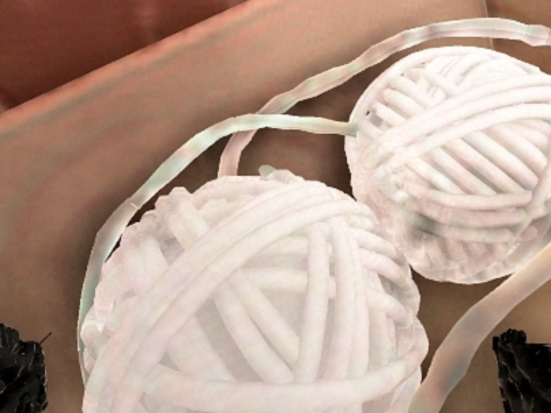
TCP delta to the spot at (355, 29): Right by 25 millimetres; up by 97 millimetres; forward by 45 millimetres
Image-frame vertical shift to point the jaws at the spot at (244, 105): Up
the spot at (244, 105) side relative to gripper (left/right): Left
